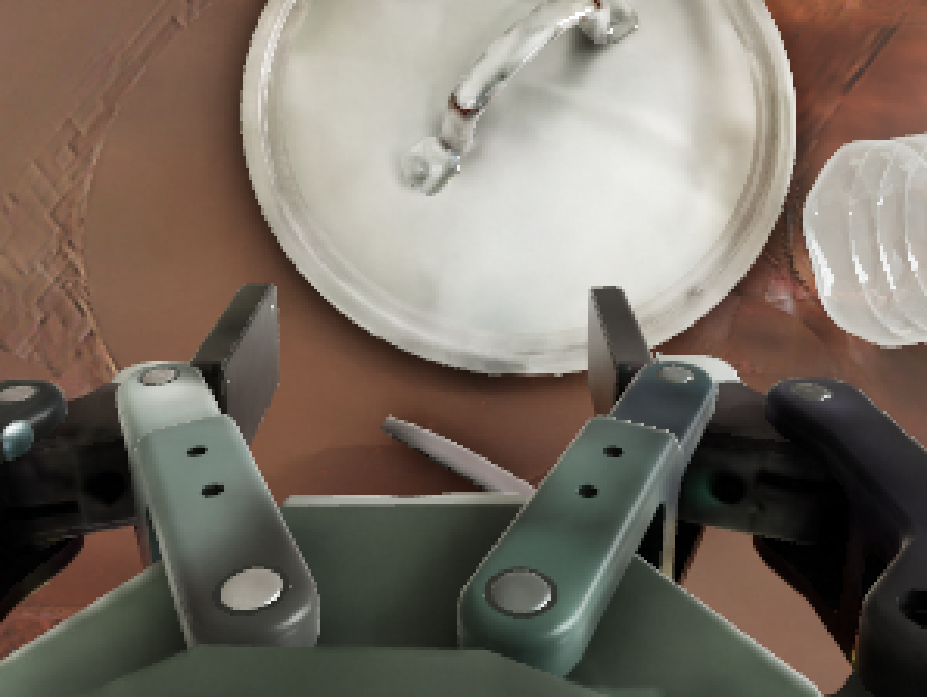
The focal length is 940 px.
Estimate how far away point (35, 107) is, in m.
0.326
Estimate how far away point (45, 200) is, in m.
0.317
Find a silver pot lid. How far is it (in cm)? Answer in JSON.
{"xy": [396, 122], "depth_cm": 31.8}
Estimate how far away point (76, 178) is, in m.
0.319
